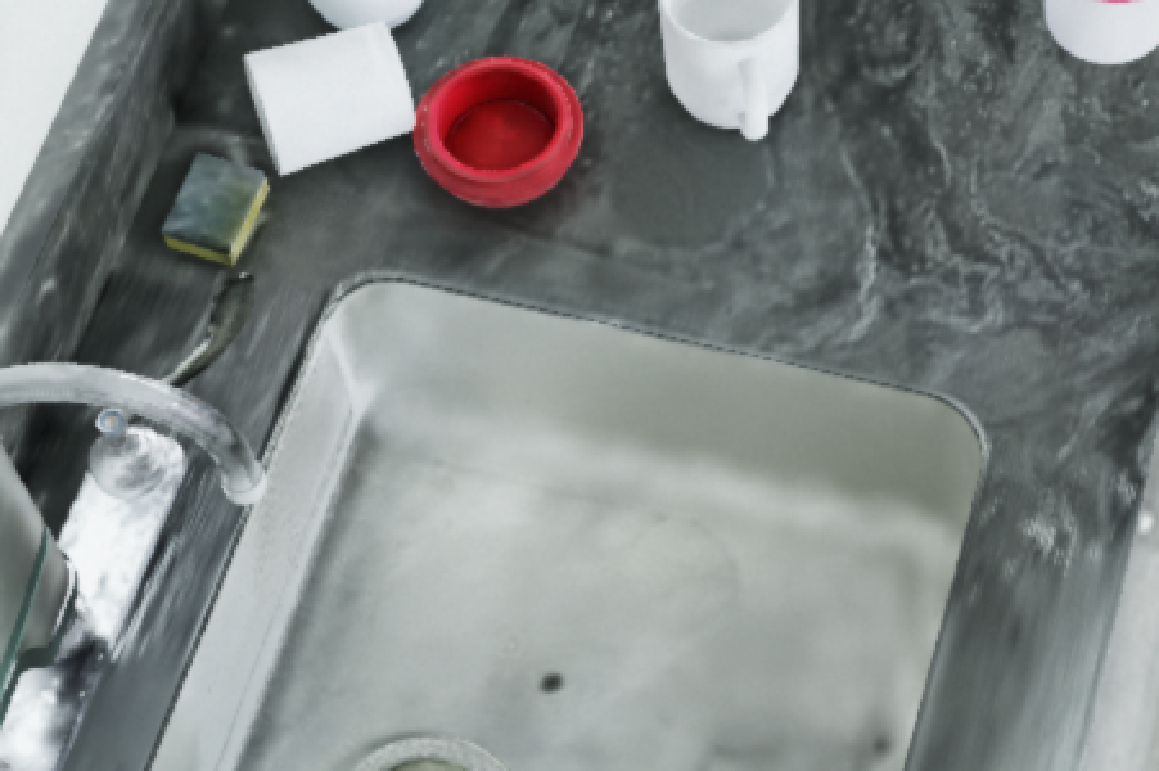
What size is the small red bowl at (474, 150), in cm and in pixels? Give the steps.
True size: about 9.8 cm
Opposite edges: (413, 132), (582, 132)
Apparent size = 582 - 413 = 169 px
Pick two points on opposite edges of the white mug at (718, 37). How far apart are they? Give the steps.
True size: about 7.7 cm
Opposite edges: (663, 37), (798, 37)
Apparent size = 798 - 663 = 135 px
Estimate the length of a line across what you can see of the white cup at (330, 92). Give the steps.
True size: about 6.7 cm
Opposite edges: (314, 39), (348, 151)
Apparent size = sqrt((348 - 314)^2 + (151 - 39)^2) = 117 px
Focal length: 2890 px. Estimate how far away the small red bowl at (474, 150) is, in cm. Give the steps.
Depth = focal length * true size / apparent size = 2890 * 9.8 / 169 = 167.6 cm
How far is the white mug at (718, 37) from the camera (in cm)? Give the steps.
Depth = focal length * true size / apparent size = 2890 * 7.7 / 135 = 164.8 cm
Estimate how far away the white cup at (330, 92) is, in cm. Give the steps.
Depth = focal length * true size / apparent size = 2890 * 6.7 / 117 = 165.5 cm
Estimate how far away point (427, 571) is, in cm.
171.9
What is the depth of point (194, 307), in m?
1.647
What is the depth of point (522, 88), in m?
1.691
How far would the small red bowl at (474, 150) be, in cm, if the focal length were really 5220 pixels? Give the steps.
Depth = focal length * true size / apparent size = 5220 * 9.8 / 169 = 302.7 cm
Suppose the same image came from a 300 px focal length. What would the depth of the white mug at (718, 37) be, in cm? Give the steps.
Depth = focal length * true size / apparent size = 300 * 7.7 / 135 = 17.1 cm
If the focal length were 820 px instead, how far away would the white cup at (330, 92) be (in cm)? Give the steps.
Depth = focal length * true size / apparent size = 820 * 6.7 / 117 = 47.0 cm
